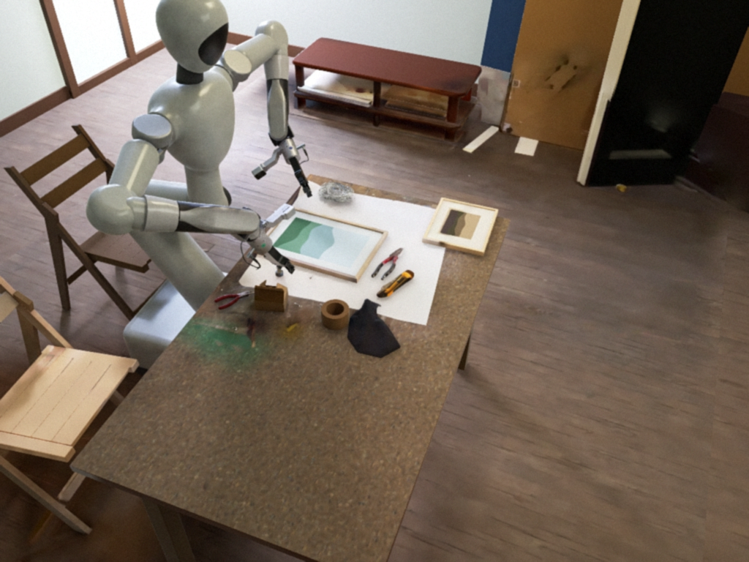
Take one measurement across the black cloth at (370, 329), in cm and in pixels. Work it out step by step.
Actual size ≈ 12.9 cm
Edge pixels: (348, 340), (385, 322)
Size in pixels = √((385 − 348)² + (340 − 322)²) = 41 px
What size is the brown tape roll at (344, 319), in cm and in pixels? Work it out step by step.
Actual size ≈ 9.5 cm
Edge pixels: (335, 299), (335, 330)
Size in pixels = 330 − 299 = 31 px
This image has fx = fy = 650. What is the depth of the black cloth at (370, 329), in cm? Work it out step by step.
Distance = focal length × actual size ÷ size in pixels = 650 × 12.9 ÷ 41 = 204.5 cm
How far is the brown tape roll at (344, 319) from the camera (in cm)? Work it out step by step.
Distance = focal length × actual size ÷ size in pixels = 650 × 9.5 ÷ 31 = 199.2 cm
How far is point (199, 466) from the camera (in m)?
1.59
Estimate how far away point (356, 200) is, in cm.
243.8
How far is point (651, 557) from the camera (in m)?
2.19
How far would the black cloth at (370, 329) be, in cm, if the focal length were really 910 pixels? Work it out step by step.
Distance = focal length × actual size ÷ size in pixels = 910 × 12.9 ÷ 41 = 286.3 cm
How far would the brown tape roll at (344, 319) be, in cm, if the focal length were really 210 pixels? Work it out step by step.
Distance = focal length × actual size ÷ size in pixels = 210 × 9.5 ÷ 31 = 64.4 cm
